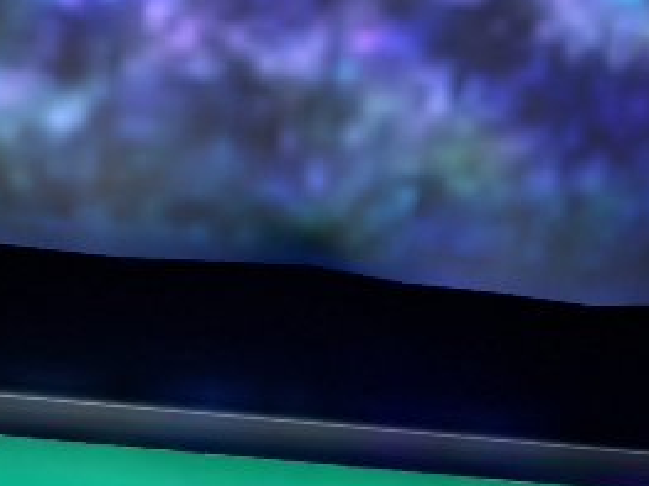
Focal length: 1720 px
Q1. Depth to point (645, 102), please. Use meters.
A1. I'd estimate 0.091 m.

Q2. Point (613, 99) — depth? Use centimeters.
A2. Roughly 9.0 cm.

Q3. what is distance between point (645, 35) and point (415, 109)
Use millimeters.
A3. roughly 12 mm

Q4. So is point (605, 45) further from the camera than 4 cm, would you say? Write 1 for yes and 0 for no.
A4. 1

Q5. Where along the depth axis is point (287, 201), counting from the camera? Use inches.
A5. Roughly 3.6 in from the viewpoint.

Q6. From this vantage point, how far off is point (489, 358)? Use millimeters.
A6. It's about 92 mm away.

